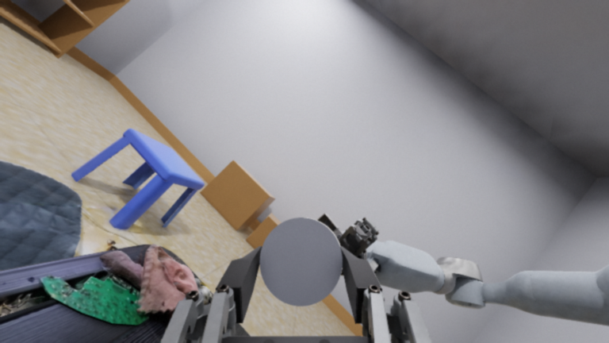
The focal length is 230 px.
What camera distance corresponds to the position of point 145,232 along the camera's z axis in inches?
36.15

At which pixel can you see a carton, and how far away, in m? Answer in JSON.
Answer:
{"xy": [244, 199], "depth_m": 1.887}

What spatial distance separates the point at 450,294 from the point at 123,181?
4.408 feet

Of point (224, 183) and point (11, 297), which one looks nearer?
point (11, 297)

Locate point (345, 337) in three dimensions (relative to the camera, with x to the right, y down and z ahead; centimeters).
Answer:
(1.5, 6.1, 8.5)

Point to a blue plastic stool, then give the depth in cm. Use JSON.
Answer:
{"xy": [171, 167], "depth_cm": 88.8}

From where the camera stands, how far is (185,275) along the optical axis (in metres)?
0.37

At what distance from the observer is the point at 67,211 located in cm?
64.4

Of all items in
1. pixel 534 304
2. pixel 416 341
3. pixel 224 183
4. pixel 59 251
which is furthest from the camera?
pixel 224 183

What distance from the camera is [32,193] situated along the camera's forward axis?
60.1 centimetres

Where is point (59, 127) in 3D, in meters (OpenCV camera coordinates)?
(-1.100, -0.197, 1.042)

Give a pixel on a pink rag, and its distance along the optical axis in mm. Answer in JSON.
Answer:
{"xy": [158, 284], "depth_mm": 320}

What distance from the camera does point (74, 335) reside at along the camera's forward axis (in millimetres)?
221

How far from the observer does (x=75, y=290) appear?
252 mm

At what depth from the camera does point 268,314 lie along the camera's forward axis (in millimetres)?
1158

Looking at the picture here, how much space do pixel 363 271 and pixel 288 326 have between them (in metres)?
1.33

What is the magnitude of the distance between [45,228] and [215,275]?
0.65m

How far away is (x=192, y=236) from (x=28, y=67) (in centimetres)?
132.1

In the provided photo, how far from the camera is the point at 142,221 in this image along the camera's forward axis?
37.69 inches

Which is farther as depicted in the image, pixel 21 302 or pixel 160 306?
pixel 160 306
